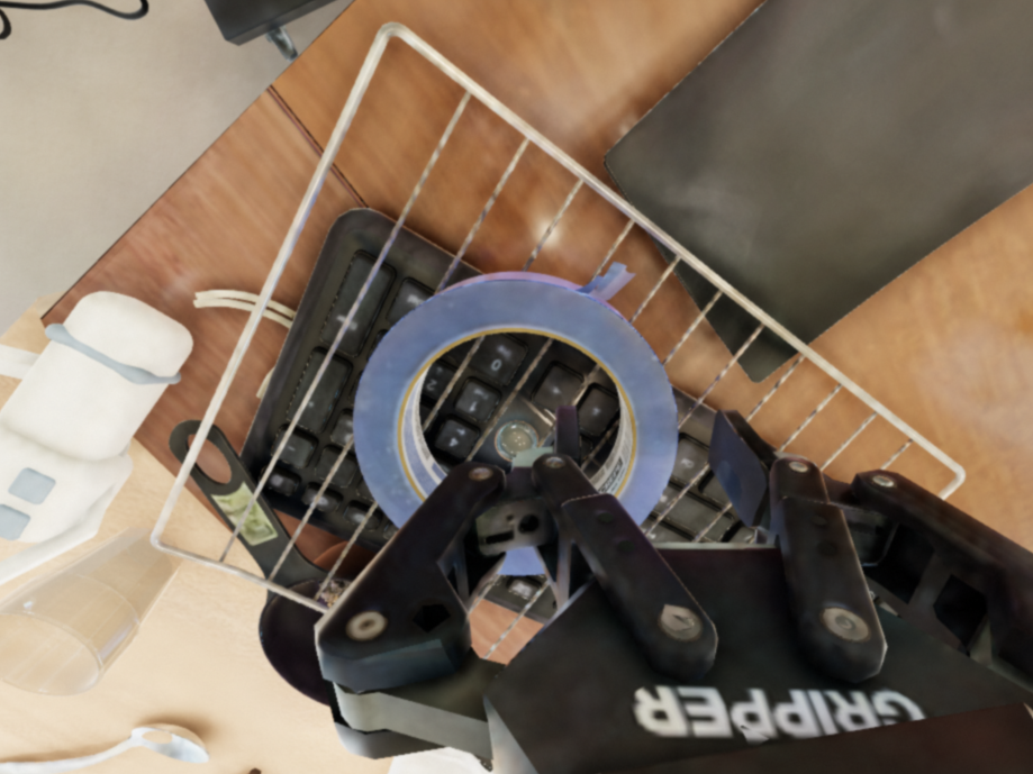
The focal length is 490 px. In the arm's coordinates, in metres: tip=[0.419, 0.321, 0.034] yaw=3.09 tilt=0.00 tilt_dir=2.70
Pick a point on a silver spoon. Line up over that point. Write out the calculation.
Silver spoon: pixel (182, 747)
Going straight down, the gripper lands at: (635, 410)
Offset right in the picture ~ -0.272 m
Offset up in the picture ~ -0.262 m
Picture right, in the arm's axes = (cos(yaw), sin(yaw)) = (cos(3.09), sin(3.09)) = (-0.999, 0.052)
Picture up, in the arm's axes = (-sin(yaw), cos(yaw)) = (-0.052, -0.999)
Move = offset right * picture right + offset up * picture up = -0.272 * (-0.999, 0.052) + (-0.262) * (-0.052, -0.999) = (0.285, 0.248) m
New position = tip + move = (0.419, 0.321) + (0.285, 0.248) = (0.704, 0.569) m
Length of the move = sqrt(0.285**2 + 0.248**2) = 0.378 m
Already lined up (within 0.02 m)? 0.378 >= 0.02, so no
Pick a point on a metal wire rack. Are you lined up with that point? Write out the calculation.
Metal wire rack: pixel (766, 320)
Going straight down, the gripper lands at: (635, 410)
Offset right in the picture ~ 0.043 m
Offset up in the picture ~ 0.036 m
Picture right, in the arm's axes = (cos(yaw), sin(yaw)) = (cos(3.09), sin(3.09)) = (-0.999, 0.052)
Picture up, in the arm's axes = (-sin(yaw), cos(yaw)) = (-0.052, -0.999)
Move = offset right * picture right + offset up * picture up = 0.043 * (-0.999, 0.052) + 0.036 * (-0.052, -0.999) = (-0.045, -0.034) m
New position = tip + move = (0.419, 0.321) + (-0.045, -0.034) = (0.374, 0.287) m
Length of the move = sqrt((-0.045)**2 + (-0.034)**2) = 0.056 m
Lined up (within 0.02 m)? 0.056 >= 0.02, so no
